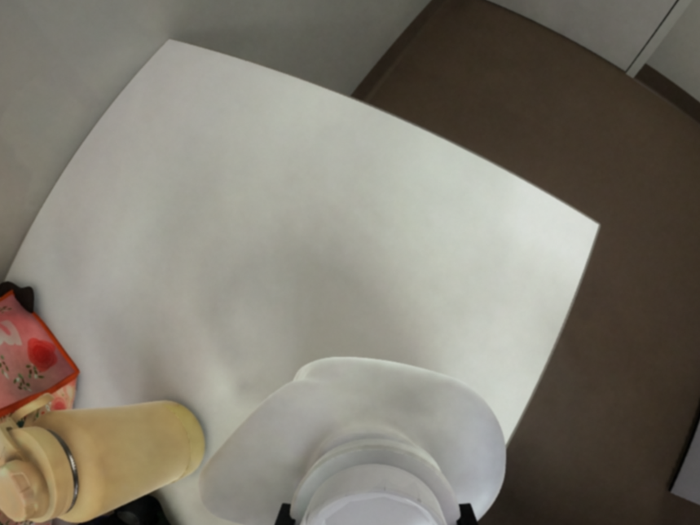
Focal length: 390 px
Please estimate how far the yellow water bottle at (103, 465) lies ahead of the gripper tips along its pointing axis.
Roughly 0.081 m.
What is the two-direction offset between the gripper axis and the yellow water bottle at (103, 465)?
0.199 m to the left, then 0.051 m down.
